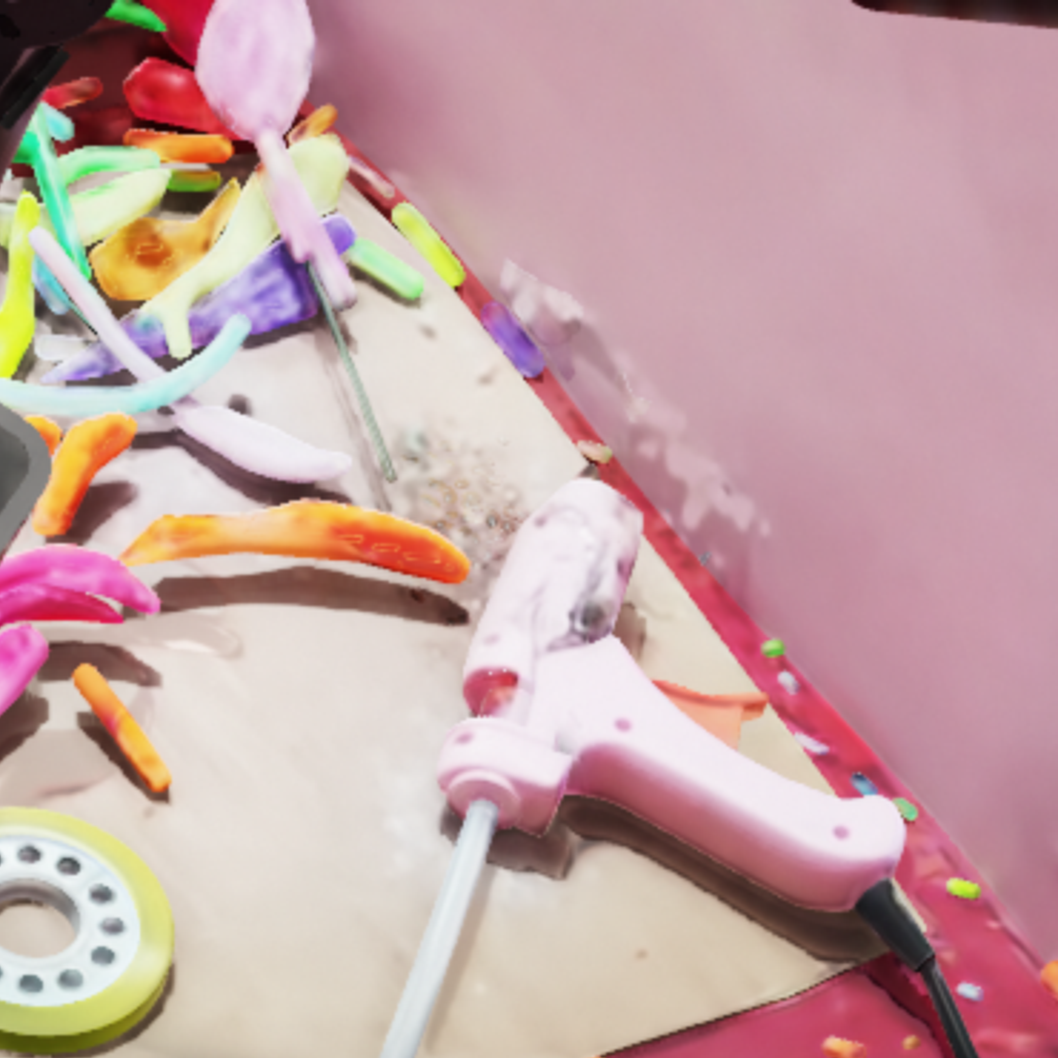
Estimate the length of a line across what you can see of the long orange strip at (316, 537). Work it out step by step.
Actual size ≈ 7.8 cm
Opposite edges: (145, 528), (454, 545)
Size in pixels = √((454 - 145)² + (545 - 528)²) = 309 px
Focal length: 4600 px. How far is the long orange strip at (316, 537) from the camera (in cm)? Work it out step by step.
Depth = focal length · actual size / size in pixels = 4600 · 7.8 / 309 = 116.1 cm
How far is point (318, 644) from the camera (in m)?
1.125
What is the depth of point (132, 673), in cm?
110.9
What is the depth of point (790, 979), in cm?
108.5
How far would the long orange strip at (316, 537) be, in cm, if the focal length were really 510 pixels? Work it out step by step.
Depth = focal length · actual size / size in pixels = 510 · 7.8 / 309 = 12.9 cm
